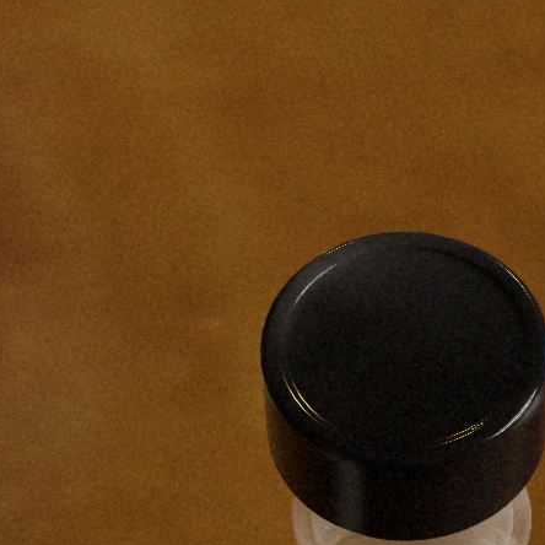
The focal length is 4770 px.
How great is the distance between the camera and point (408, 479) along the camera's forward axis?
56.6cm

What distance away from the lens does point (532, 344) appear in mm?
574

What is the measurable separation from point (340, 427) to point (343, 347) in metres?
0.01

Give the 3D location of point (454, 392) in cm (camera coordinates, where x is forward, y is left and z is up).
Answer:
(57.0, -2.2, -1.4)

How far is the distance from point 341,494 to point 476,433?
0.061 ft

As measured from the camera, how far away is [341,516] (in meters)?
0.58

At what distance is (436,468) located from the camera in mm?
565

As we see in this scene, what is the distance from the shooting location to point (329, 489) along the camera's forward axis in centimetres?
57.2

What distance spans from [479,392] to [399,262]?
2.2cm

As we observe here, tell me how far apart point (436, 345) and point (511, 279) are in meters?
0.01

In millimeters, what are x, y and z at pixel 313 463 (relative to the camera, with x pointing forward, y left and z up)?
(570, -5, -23)

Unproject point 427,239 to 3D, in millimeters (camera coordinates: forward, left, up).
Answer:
(584, -19, 4)

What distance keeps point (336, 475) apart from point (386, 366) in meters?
0.01

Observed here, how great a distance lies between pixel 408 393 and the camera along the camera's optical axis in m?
0.57

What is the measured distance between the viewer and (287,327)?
57.7 centimetres

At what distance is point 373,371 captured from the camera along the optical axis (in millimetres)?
573

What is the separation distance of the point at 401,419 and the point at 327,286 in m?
0.02

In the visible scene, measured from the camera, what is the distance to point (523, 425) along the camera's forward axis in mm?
570
